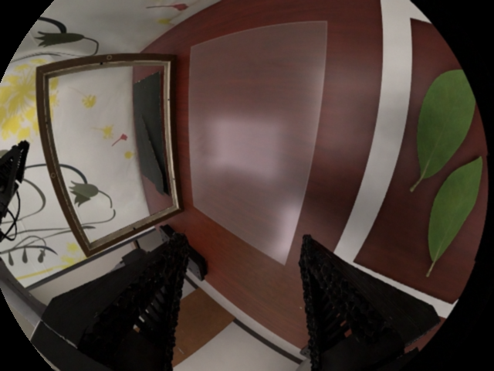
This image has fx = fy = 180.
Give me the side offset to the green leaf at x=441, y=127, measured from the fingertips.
14.6 cm to the right.
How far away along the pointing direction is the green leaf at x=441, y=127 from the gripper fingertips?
1.6 cm.
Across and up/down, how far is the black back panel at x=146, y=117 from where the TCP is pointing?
24.7 cm to the left, 4.8 cm up.
